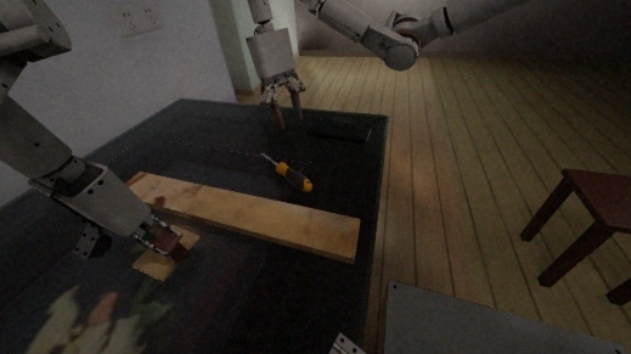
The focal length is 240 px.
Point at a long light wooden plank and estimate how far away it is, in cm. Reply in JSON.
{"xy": [275, 225], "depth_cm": 44.6}
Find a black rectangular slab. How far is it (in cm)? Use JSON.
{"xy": [345, 129], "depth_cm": 69.2}
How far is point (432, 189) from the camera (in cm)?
158.4
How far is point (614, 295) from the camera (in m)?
0.994
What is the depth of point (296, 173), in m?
0.541
